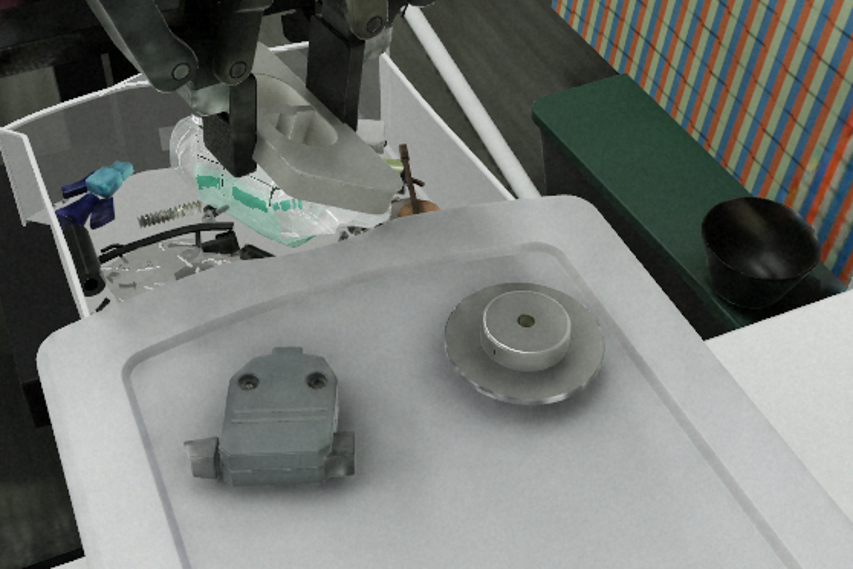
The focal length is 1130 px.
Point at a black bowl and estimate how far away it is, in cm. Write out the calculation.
Position in the image: (752, 228)
Edge pixels: (712, 207), (792, 287)
Apparent size = √((792 - 712)² + (287 - 207)²) = 113 px
True size ≈ 14.4 cm
Distance from the camera = focal length × true size / apparent size = 1130 × 14.4 / 113 = 144.0 cm
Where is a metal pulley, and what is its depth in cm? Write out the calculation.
Position in the image: (534, 328)
Edge pixels: (445, 344), (604, 344)
Apparent size = 604 - 445 = 159 px
True size ≈ 4.4 cm
Distance from the camera = focal length × true size / apparent size = 1130 × 4.4 / 159 = 31.3 cm
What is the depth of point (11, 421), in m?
1.513
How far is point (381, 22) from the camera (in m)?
0.338
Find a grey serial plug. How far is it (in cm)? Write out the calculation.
Position in the image: (271, 425)
Edge pixels: (265, 354), (270, 486)
Apparent size = √((270 - 265)² + (486 - 354)²) = 132 px
True size ≈ 3.5 cm
Distance from the camera = focal length × true size / apparent size = 1130 × 3.5 / 132 = 30.0 cm
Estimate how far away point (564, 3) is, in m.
1.899
